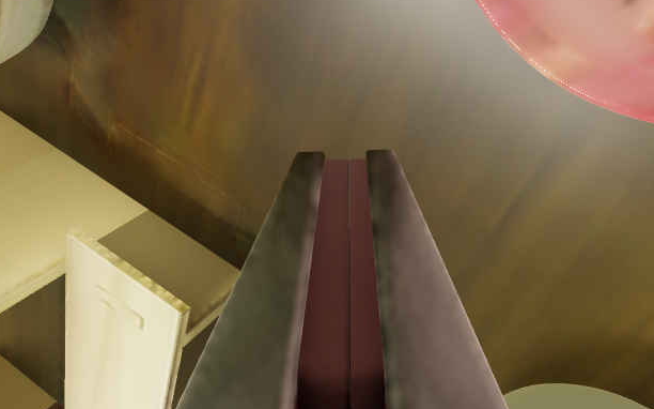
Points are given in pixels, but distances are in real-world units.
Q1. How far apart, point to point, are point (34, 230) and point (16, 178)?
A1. 1.6 inches

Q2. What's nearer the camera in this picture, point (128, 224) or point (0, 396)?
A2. point (128, 224)

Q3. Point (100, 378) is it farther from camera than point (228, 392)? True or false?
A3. true

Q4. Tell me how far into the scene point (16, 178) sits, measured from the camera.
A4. 12.1 inches

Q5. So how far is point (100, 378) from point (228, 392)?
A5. 12.1 inches

